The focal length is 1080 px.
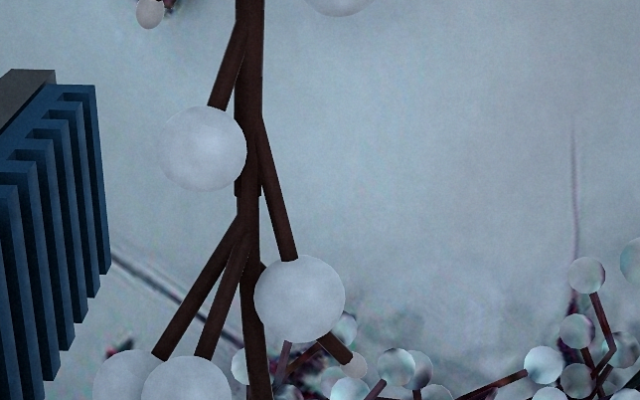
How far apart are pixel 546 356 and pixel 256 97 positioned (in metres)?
0.197

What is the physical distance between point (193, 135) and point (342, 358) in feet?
0.130

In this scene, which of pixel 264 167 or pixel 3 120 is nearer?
pixel 3 120

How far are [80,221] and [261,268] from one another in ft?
0.166

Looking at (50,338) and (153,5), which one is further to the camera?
(153,5)

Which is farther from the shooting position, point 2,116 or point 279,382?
point 279,382

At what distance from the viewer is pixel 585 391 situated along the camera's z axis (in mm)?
319

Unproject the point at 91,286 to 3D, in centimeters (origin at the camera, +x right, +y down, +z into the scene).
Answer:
(-1.8, 0.7, 8.7)

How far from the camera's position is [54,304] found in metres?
0.079

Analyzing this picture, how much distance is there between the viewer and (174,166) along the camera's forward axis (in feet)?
0.398

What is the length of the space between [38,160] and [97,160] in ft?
0.045

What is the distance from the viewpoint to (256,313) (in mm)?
134

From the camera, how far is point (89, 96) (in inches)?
3.35

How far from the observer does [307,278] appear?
129 mm

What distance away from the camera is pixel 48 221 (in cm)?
7.6

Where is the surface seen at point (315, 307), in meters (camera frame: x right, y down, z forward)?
(-0.001, 0.013, 0.128)

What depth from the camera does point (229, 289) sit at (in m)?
0.128
